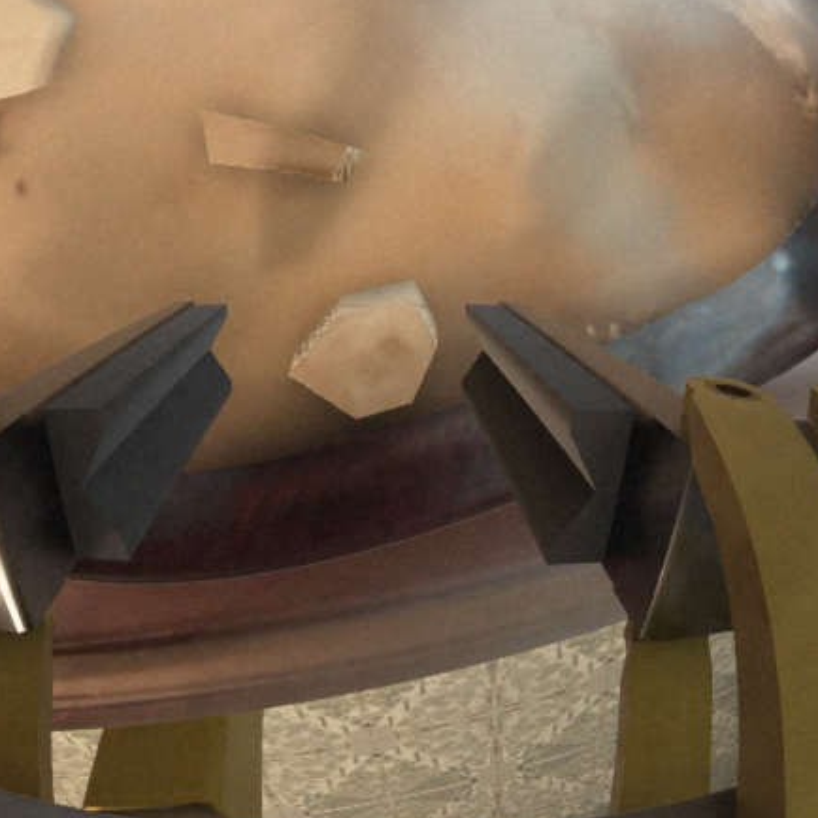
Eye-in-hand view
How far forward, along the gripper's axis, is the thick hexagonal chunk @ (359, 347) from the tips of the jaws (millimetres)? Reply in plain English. 15 millimeters in the pointing direction.
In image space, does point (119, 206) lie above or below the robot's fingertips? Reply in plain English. Point (119, 206) appears above the robot's fingertips in the frame.
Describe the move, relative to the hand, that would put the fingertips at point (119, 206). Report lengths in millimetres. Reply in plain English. Move the gripper 60 millimeters to the left, 34 millimeters up and 23 millimeters forward.
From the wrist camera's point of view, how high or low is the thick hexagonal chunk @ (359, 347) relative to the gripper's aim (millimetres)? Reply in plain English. A correction of 4 millimeters down.
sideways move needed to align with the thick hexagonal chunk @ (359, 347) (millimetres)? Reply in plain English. 3 millimeters to the right, more or less.
